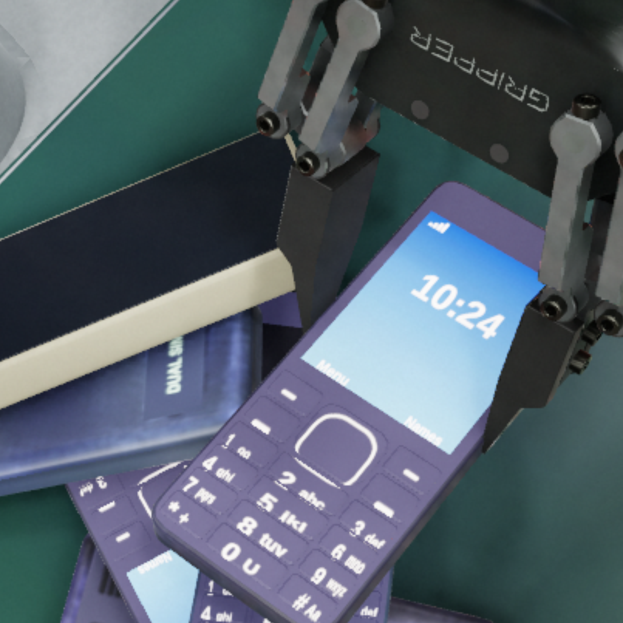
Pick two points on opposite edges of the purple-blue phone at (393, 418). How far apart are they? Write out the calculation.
Physical size ≈ 5.6 cm
Opposite edges: (297, 341), (465, 475)
Size in the image = sqrt((465 - 297)^2 + (475 - 341)^2) = 215 px
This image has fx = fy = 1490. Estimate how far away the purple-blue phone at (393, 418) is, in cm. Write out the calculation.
Distance from the camera = focal length * physical size / size in the image = 1490 * 5.6 / 215 = 38.8 cm
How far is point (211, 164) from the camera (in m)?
0.482
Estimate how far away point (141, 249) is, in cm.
46.1
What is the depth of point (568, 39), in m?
0.286
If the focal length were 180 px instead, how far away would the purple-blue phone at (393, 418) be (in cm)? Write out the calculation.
Distance from the camera = focal length * physical size / size in the image = 180 * 5.6 / 215 = 4.7 cm
